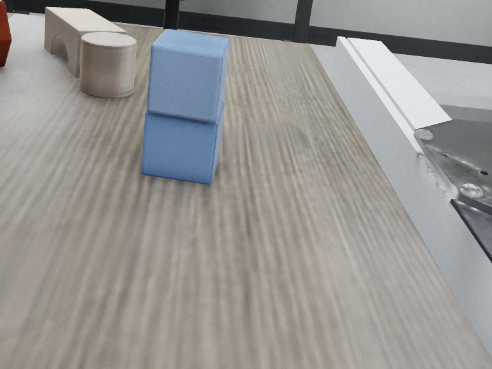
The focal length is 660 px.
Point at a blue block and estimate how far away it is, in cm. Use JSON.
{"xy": [200, 80], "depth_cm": 25.3}
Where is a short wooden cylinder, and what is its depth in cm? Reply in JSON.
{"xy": [99, 64], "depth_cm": 34.4}
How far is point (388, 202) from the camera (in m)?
0.276
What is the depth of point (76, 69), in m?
0.375
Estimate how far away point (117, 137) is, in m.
0.305
